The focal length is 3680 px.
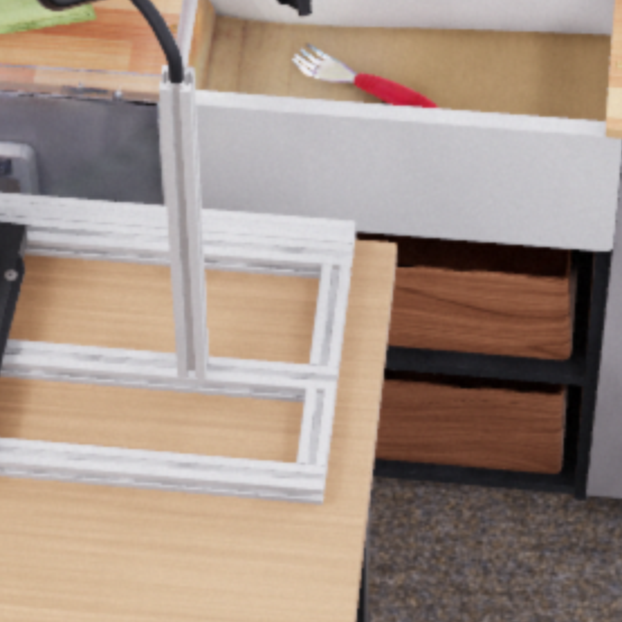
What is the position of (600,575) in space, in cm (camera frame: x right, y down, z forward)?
(24.2, 22.1, 309.5)

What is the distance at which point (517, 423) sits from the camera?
3.07 m

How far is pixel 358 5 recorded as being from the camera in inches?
112.88

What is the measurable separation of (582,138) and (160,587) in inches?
19.30

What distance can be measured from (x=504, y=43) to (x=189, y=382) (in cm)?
46.1

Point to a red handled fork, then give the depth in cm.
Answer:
[396,97], 282.8 cm

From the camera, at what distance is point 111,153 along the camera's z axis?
279.4cm

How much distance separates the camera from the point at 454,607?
3078 millimetres

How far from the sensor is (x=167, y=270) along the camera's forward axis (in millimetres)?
2638

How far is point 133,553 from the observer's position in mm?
2501

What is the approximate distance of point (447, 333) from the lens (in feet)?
9.78

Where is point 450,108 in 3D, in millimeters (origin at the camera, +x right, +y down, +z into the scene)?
(107, -156, 2831)

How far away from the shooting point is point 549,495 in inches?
123.65
